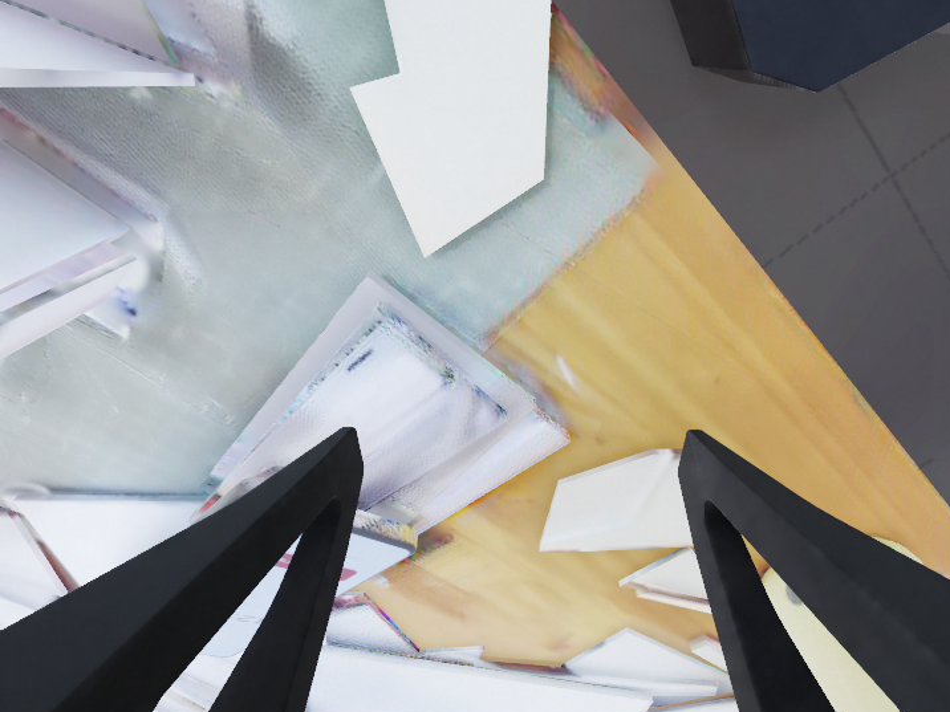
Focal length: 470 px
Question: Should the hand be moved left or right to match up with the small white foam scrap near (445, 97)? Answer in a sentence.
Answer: Horizontally, the small white foam scrap near (445, 97) is offset from the gripper to the left.

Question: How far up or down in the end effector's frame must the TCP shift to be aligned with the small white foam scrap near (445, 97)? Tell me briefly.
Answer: The gripper should go 7.0 centimetres up.

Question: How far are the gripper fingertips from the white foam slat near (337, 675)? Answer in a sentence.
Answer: The Euclidean distance from the gripper fingertips to the white foam slat near (337, 675) is 26.1 centimetres.

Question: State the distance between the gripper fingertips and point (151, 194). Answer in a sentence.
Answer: Measured at the fingertips, my distance to point (151, 194) is 13.2 centimetres.

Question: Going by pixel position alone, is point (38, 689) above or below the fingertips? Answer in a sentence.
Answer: Point (38, 689) appears below the fingertips in the photo.

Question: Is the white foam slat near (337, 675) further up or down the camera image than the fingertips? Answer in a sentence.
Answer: The white foam slat near (337, 675) is further down in the camera image.

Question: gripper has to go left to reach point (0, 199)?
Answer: Yes.

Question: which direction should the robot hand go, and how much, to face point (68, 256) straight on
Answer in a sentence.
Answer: In the wrist camera view, aligning the jaws with point (68, 256) takes a move of 12.0 centimetres left and 3.3 centimetres up.

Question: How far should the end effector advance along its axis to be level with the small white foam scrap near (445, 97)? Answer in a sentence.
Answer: The approach depth from the fingertips to the small white foam scrap near (445, 97) is about 5.1 centimetres.

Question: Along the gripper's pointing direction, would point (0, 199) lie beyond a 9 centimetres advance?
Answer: No.

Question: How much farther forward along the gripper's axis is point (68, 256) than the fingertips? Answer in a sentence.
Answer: The forward offset of point (68, 256) from the gripper's fingertips along the approach axis is 3.5 centimetres.

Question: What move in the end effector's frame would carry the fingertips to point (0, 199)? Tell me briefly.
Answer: You'd move 13.4 centimetres left, 4.7 centimetres up and 3.9 centimetres forward.

